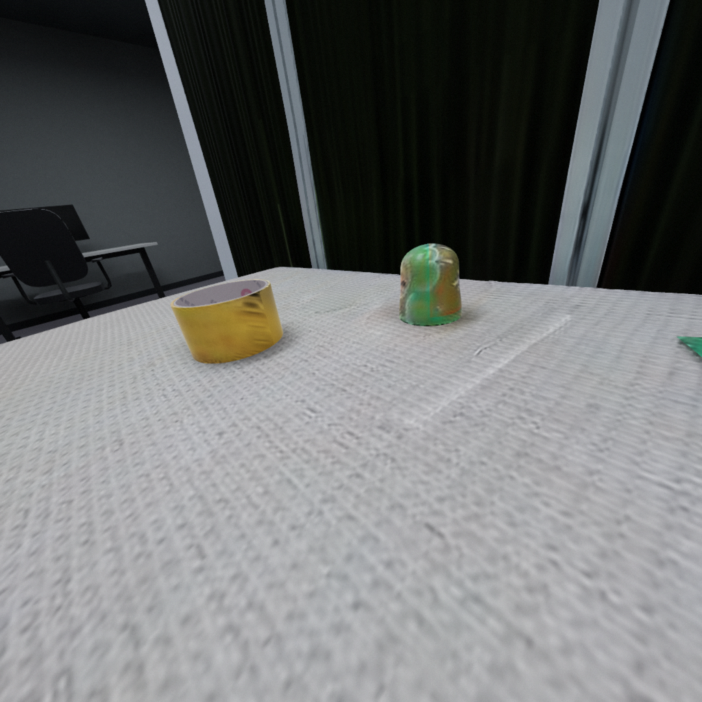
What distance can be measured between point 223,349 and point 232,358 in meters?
0.01

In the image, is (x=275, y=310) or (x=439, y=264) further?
(x=275, y=310)

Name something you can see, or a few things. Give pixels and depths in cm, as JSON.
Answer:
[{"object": "yellow tape roll", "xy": [237, 330], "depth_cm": 24.0}]

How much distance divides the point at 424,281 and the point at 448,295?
0.03 meters

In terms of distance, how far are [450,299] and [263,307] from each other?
0.531 ft

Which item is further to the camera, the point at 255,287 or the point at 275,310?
the point at 255,287

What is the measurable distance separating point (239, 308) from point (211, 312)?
2.1cm

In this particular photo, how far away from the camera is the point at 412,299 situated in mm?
258

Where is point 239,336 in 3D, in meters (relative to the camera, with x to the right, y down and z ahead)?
(-0.093, -0.012, 0.242)

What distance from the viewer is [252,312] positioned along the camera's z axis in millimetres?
243

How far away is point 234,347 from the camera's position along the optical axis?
0.24 meters

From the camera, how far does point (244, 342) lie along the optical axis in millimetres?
246

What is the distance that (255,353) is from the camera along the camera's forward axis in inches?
10.01

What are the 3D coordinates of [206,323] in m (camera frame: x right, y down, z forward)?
(-0.115, -0.022, 0.232)

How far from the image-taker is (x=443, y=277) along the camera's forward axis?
24.3cm

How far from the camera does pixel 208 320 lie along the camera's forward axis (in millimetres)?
231

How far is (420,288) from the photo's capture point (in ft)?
0.82
